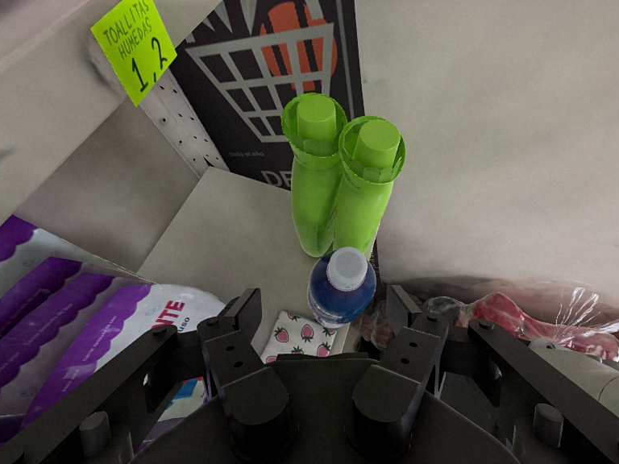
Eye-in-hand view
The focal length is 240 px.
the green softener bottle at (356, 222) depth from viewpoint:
0.270 m
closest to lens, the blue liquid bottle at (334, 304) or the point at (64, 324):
the blue liquid bottle at (334, 304)
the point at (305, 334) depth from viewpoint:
0.414 m
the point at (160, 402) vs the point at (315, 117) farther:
the point at (315, 117)
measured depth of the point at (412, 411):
0.052 m
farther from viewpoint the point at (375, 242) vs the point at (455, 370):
the point at (375, 242)
